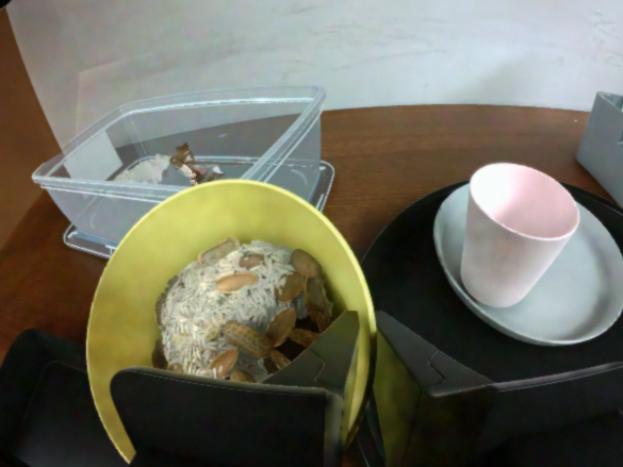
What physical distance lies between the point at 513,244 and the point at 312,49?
0.409 meters

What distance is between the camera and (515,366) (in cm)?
18.3

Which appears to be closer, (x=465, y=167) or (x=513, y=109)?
(x=465, y=167)

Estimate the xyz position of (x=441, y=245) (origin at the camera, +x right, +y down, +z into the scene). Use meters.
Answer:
(0.108, 0.010, 0.261)

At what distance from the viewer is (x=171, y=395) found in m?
0.034

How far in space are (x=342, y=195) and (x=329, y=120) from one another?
18.8cm

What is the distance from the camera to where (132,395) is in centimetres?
3.5

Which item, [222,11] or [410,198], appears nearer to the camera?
[410,198]

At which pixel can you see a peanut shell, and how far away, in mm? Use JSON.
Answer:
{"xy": [251, 343], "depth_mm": 122}

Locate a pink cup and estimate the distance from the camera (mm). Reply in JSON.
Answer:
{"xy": [498, 226], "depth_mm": 162}

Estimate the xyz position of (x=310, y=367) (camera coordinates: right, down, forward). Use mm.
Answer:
(0, 27, 62)

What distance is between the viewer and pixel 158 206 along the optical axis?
0.416 ft

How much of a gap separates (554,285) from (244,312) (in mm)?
242

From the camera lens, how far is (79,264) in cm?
31.6

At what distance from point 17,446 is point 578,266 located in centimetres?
51.6

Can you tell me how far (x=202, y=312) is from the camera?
5.35 inches

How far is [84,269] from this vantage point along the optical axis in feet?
1.012

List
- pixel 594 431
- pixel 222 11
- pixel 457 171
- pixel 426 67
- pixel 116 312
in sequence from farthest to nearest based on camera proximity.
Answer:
pixel 426 67 > pixel 222 11 > pixel 457 171 > pixel 116 312 > pixel 594 431

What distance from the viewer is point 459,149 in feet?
1.270
